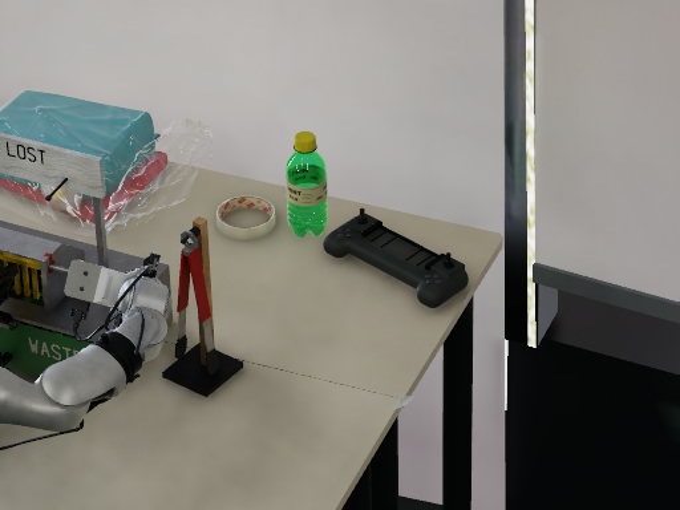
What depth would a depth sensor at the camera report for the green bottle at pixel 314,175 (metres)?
approx. 3.88 m
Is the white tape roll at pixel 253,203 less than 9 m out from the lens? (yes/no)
yes
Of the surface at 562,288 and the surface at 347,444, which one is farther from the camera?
the surface at 562,288
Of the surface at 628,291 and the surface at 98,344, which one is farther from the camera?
the surface at 628,291
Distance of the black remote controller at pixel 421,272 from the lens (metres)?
approx. 3.82 m
